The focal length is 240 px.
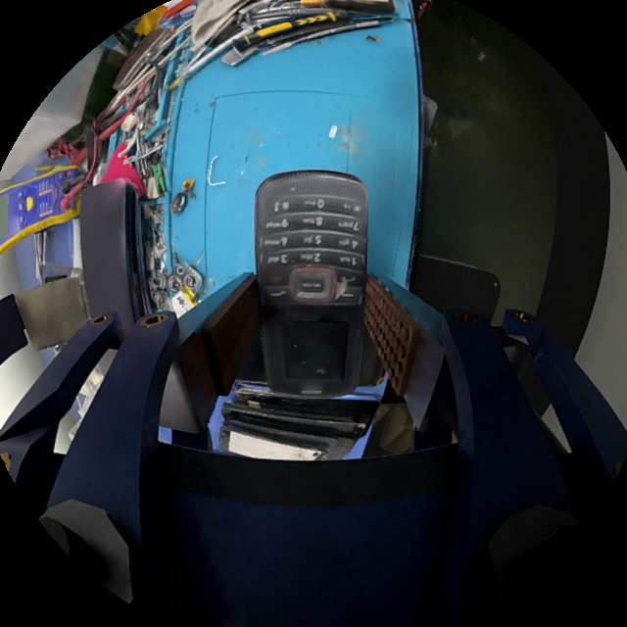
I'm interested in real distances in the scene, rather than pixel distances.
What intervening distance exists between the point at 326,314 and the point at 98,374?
13.04 inches

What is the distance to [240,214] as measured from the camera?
0.569ft

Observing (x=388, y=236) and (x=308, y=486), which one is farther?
(x=388, y=236)

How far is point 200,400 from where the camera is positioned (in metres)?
0.05

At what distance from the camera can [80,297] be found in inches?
6.72

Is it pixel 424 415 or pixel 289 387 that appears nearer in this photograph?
pixel 424 415

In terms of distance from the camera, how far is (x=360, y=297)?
93 mm

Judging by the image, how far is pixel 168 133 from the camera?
0.460 ft

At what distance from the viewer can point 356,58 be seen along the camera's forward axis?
4.57 inches

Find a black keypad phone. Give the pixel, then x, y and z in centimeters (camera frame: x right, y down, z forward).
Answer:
(310, 252), at (-0.1, -2.3, 8.6)

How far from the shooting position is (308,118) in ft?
0.47

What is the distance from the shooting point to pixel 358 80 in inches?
5.00

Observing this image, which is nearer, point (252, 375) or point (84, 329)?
point (84, 329)

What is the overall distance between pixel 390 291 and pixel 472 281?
2.194 feet

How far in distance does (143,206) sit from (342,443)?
0.32m

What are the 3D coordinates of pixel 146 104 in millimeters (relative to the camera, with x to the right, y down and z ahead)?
(-156, -196, 119)

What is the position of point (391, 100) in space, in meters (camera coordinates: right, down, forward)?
(0.065, -0.178, 0.133)

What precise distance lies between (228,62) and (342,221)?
20.4 cm
